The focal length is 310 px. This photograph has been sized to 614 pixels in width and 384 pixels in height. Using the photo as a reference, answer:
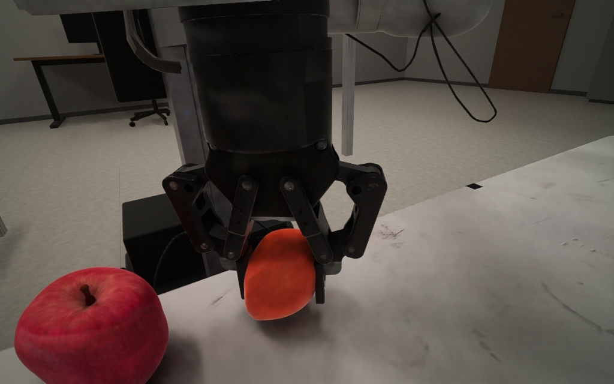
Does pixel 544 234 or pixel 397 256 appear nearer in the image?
pixel 397 256

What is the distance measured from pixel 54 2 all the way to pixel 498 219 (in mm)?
404

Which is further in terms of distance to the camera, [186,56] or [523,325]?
[186,56]

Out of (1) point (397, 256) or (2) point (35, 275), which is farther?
(2) point (35, 275)

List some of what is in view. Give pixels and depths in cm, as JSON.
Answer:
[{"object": "red apple", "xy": [90, 320], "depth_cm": 16.0}]

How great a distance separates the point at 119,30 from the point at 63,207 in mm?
1483

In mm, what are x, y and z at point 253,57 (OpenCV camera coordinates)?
(-23, -58, 133)

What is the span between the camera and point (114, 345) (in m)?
0.16

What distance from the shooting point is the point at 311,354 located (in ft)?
0.68

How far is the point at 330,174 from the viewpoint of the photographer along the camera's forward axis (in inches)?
7.14

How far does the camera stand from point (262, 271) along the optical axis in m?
0.20

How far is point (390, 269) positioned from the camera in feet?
0.93

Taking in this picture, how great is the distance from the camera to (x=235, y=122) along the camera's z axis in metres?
0.15

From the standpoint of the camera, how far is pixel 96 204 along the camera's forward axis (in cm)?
165.9

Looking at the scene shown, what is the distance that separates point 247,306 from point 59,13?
18.3 cm

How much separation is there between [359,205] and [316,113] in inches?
2.42

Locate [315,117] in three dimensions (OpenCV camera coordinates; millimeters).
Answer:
(4, -38, 156)

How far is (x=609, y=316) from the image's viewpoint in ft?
0.74
